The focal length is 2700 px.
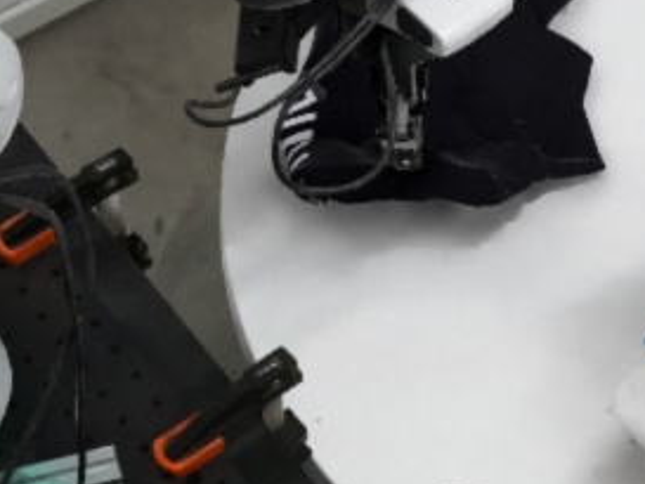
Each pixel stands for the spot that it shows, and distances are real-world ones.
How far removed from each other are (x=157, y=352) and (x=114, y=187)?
126 mm

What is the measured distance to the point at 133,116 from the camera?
2989 millimetres

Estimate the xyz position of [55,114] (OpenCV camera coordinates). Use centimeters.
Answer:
(-29.3, -14.1, 299.4)

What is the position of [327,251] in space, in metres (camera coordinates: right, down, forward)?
(0.003, 0.007, 1.970)

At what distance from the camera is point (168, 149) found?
9.705 feet

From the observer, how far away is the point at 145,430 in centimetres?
172.0

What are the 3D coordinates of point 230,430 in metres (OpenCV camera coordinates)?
(-0.058, 0.120, 1.733)

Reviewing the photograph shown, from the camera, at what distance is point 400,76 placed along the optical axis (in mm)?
1790

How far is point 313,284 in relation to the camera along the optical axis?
6.402 feet

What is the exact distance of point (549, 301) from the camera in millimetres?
1936

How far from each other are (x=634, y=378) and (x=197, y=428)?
0.930ft

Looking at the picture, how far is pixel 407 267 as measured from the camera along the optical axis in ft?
6.425

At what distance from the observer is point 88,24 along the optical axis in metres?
3.078

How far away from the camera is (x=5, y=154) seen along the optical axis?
6.165ft
